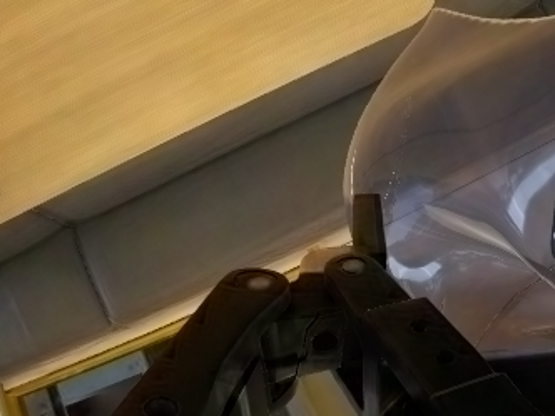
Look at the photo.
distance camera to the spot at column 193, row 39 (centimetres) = 80.3
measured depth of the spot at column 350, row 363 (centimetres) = 12.8
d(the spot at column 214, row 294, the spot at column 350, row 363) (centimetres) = 3.3
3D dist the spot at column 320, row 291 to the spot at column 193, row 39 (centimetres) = 72.7
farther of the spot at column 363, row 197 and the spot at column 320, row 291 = spot at column 363, row 197
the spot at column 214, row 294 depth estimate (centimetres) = 11.7
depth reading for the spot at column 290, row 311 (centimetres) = 12.0
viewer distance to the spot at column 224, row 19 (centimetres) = 78.9
